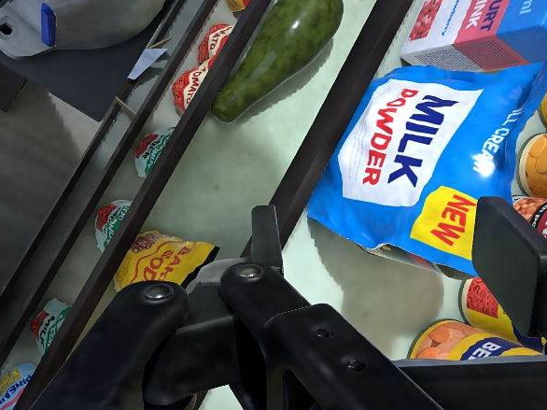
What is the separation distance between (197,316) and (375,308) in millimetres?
313

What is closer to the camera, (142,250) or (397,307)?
(397,307)

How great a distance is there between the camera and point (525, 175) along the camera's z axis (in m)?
0.45

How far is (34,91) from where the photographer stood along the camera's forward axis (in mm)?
1290

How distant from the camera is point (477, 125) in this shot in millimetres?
309

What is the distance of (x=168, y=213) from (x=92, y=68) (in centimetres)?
23.4

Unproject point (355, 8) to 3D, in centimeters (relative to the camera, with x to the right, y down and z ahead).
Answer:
(9.9, -23.8, 73.0)

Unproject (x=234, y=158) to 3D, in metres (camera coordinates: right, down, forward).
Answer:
(-0.044, -0.053, 0.682)

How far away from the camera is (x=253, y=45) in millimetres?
643

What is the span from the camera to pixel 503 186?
29.2cm

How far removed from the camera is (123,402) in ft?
0.30

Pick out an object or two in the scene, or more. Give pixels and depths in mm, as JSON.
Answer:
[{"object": "green produce", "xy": [302, 35], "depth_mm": 627}]

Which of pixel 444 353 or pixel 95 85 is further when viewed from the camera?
pixel 95 85

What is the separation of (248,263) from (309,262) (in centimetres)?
26.8

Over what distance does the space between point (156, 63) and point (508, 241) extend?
115.8 cm

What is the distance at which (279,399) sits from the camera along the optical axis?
10.1cm

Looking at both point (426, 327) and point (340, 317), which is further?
point (426, 327)

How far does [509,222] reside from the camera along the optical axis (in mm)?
147
